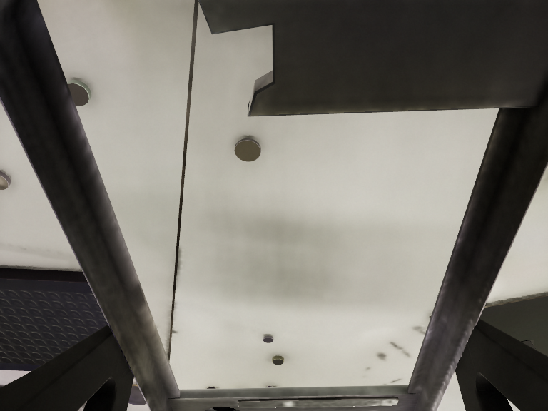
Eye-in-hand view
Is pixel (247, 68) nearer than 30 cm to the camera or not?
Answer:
Yes
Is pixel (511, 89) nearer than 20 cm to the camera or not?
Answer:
Yes
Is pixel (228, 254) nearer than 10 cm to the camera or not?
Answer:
No
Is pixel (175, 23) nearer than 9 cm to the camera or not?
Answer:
No
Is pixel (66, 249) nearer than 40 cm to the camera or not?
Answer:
Yes
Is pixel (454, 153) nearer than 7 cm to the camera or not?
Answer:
No
